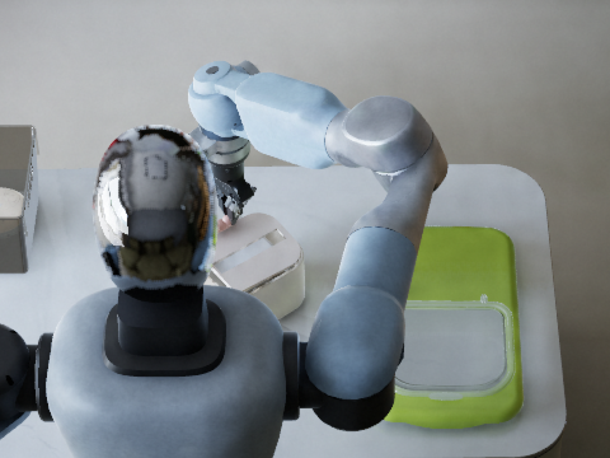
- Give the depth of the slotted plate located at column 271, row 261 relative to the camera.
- About 312 centimeters
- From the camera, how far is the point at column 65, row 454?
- About 302 centimeters
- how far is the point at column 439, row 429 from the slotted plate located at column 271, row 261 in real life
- About 35 centimeters
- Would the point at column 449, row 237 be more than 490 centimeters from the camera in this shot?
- No
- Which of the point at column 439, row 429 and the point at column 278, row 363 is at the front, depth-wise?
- The point at column 278, row 363
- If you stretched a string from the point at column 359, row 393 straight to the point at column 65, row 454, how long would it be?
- About 79 centimeters
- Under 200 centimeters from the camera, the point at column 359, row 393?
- No
